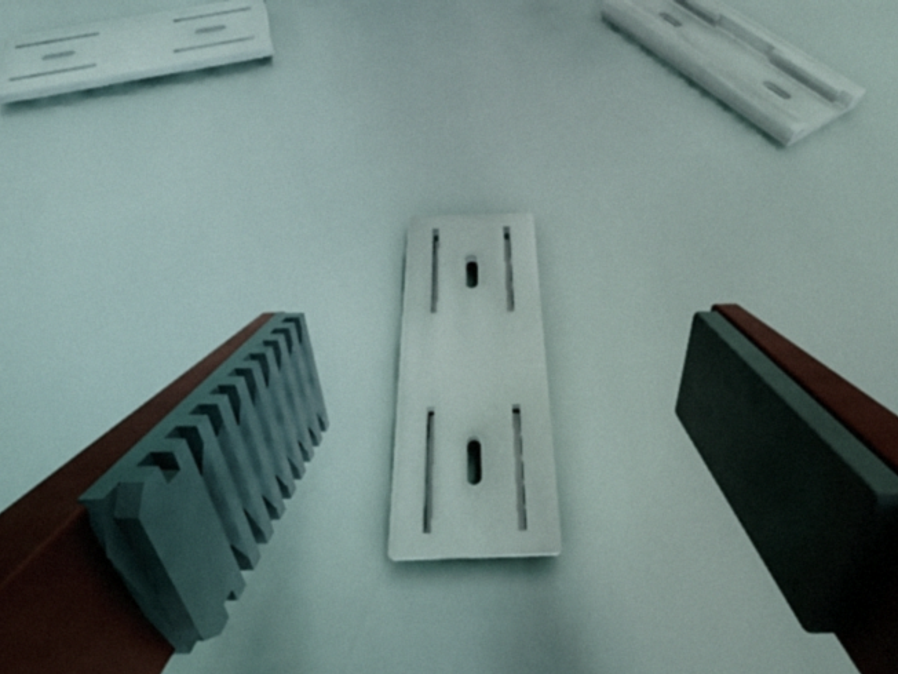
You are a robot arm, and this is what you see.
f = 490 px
By my estimate, the white slotted plate located at <493, 357> is 0.136 m from the camera.
In reality, the white slotted plate located at <493, 357> is 0.041 m wide.
